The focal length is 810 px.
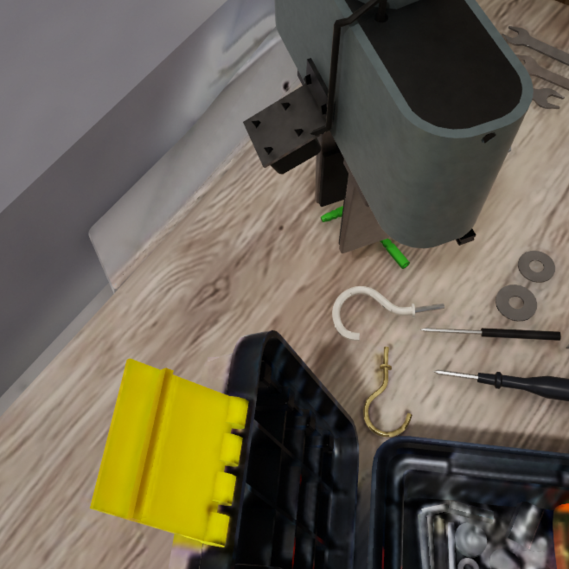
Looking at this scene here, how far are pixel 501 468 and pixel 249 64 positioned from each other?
340 mm

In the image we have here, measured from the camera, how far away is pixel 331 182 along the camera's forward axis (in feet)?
1.48

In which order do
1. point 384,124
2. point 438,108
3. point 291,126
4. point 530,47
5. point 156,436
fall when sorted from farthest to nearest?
point 530,47 > point 291,126 > point 384,124 > point 438,108 > point 156,436

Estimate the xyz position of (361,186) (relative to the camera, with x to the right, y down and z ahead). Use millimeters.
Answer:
(33, -43, 350)

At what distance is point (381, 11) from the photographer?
28.7 cm

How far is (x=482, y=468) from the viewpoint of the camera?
0.39 m

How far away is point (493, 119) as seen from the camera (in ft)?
0.89

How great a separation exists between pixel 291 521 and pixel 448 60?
0.19 m

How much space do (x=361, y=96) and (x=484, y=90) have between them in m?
0.05

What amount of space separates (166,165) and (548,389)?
286 mm

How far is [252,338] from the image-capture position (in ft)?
0.98

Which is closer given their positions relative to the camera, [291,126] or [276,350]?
[276,350]

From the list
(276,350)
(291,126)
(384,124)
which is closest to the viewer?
(384,124)

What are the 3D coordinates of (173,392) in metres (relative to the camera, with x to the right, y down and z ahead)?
(-0.036, 0.034, 0.264)

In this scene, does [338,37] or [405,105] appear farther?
[338,37]

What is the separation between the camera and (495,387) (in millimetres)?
475

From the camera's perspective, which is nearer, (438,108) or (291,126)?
(438,108)

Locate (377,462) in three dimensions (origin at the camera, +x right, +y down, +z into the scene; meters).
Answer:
(0.042, 0.080, 0.388)

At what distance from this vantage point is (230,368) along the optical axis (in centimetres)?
29.4

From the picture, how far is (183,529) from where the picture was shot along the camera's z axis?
255mm

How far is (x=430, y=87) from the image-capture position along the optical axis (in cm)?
27.7

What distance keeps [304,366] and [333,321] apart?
17.0cm

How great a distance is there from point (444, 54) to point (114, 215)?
0.32m
